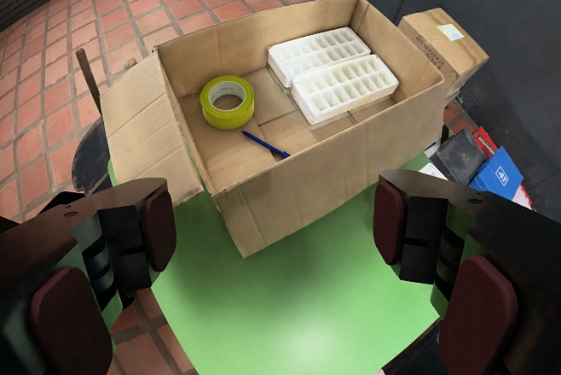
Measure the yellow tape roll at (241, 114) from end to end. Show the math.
Real span: about 10.9 cm
Opposite edges: (200, 102), (253, 102)
Span in the image = 253 - 200 = 53 px
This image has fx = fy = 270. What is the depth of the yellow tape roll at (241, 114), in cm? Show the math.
Depth = focal length * real span / span in the image = 270 * 10.9 / 53 = 55.5 cm
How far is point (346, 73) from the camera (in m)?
0.59
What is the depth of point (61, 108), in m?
1.34
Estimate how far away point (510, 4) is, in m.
0.93
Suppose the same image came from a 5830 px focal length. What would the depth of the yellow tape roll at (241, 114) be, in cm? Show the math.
Depth = focal length * real span / span in the image = 5830 * 10.9 / 53 = 1199.0 cm
